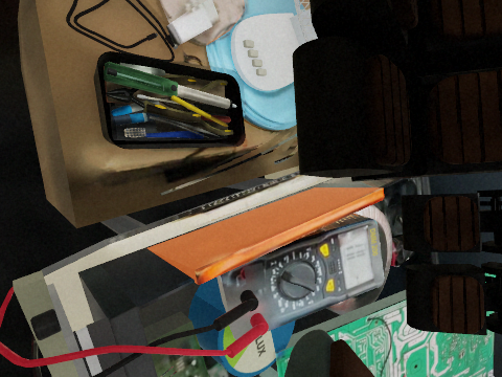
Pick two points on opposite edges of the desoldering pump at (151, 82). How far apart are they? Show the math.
Real size ≈ 16.9 cm
Endpoints: (103, 70), (231, 102)
Size in pixels = √((231 − 103)² + (102 − 70)²) = 132 px
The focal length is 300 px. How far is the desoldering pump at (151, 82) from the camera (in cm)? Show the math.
Depth = focal length × real size ÷ size in pixels = 300 × 16.9 ÷ 132 = 38.4 cm
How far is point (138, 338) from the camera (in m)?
0.15
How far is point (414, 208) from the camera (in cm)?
10.2
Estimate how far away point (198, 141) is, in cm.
48.4
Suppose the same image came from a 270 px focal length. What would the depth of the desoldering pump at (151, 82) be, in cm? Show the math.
Depth = focal length × real size ÷ size in pixels = 270 × 16.9 ÷ 132 = 34.6 cm
